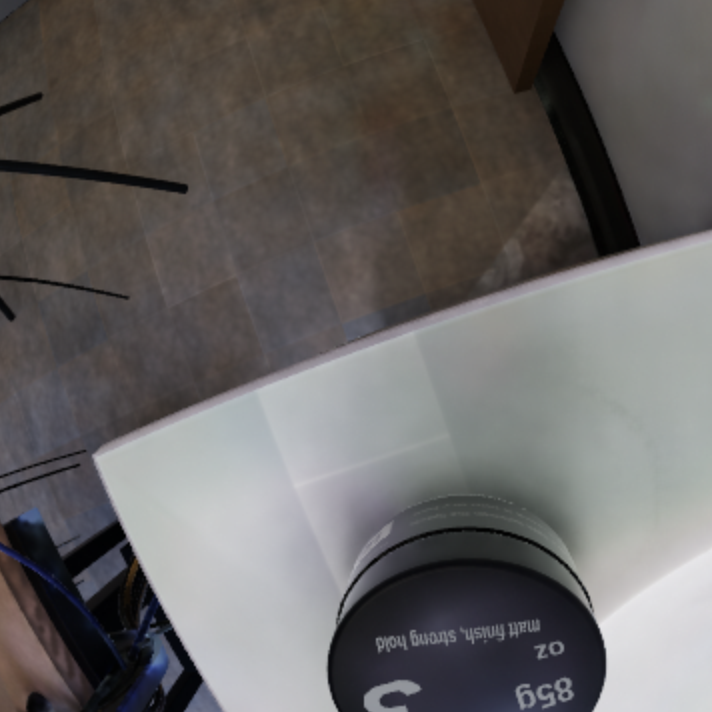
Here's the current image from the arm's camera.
A straight line from the black round jar at (x=491, y=515) to pixel (x=23, y=585) would be 28 cm long.
Comparing how far pixel (x=157, y=315) and pixel (x=361, y=647) are from the camera, the nearer is pixel (x=361, y=647).
The black round jar at (x=491, y=515) has a depth from the camera of 14 cm.
In this photo, of pixel (x=23, y=585) and pixel (x=177, y=319), the more distant one is pixel (x=177, y=319).
The range from the camera to pixel (x=347, y=219) is 104 cm.
The estimated depth of pixel (x=299, y=271) from the camera is 106 cm.
In the real scene, pixel (x=361, y=647) and pixel (x=155, y=369) are separated by 110 cm, point to point.
